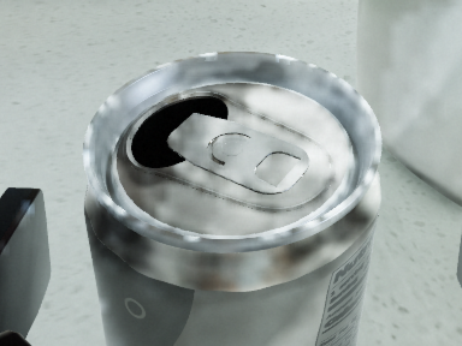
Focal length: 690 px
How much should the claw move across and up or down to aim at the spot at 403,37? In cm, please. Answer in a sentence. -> The lateral and vertical move bringing the gripper in line with the spot at 403,37 is 7.1 cm to the right and 0.5 cm up.
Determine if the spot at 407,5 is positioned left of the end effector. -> Nope.
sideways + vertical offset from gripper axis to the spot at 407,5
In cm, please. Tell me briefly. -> You'd move 7.0 cm to the right and 2.0 cm up.
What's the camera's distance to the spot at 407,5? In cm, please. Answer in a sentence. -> The camera is separated from the spot at 407,5 by 28.7 cm.
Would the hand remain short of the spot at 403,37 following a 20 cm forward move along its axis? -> Nope.
